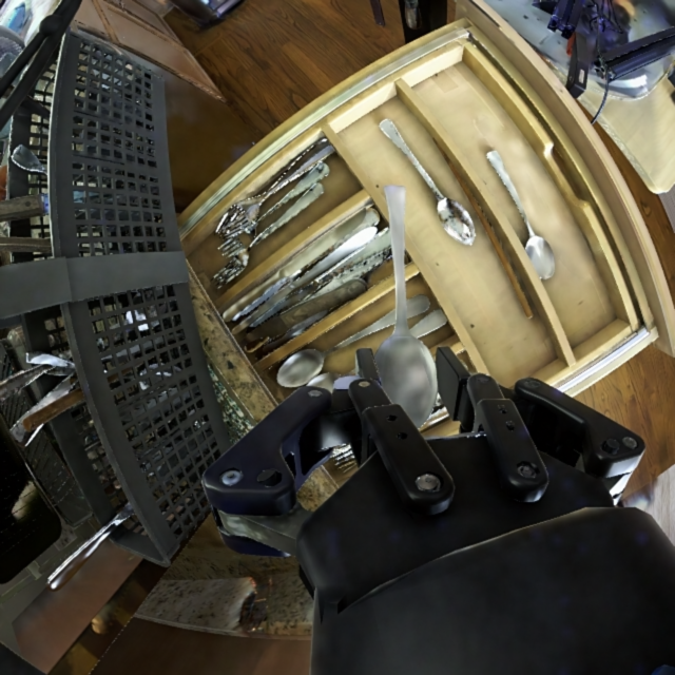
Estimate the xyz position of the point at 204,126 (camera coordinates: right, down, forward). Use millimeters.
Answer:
(-340, -538, 690)

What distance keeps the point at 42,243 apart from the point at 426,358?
304 millimetres

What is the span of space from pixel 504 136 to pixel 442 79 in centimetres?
9.9

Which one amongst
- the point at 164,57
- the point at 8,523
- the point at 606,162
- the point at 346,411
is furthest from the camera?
the point at 164,57

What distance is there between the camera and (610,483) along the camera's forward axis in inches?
2.79

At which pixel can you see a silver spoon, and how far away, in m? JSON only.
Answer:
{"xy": [411, 389], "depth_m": 0.168}

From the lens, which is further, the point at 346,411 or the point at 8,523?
the point at 8,523

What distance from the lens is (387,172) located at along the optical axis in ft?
1.119

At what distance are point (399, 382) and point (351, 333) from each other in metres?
0.226

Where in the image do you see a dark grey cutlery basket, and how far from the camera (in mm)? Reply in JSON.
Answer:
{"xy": [22, 285], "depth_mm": 135}

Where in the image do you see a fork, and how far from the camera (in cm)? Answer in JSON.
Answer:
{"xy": [294, 167], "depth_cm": 35.3}

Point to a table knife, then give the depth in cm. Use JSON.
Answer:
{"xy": [335, 233], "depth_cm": 36.2}

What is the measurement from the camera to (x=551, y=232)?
0.312 meters

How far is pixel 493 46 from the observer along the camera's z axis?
0.804 feet

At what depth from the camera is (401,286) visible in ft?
0.555

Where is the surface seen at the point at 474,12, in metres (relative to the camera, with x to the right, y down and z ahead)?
(0.149, -0.354, 0.220)

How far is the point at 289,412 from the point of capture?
0.106 meters

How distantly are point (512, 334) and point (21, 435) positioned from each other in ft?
1.645

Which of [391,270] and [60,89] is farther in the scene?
[391,270]

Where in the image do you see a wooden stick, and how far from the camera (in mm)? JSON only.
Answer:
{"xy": [499, 249], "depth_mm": 324}

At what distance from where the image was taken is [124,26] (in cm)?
57.1

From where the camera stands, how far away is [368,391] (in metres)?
0.117
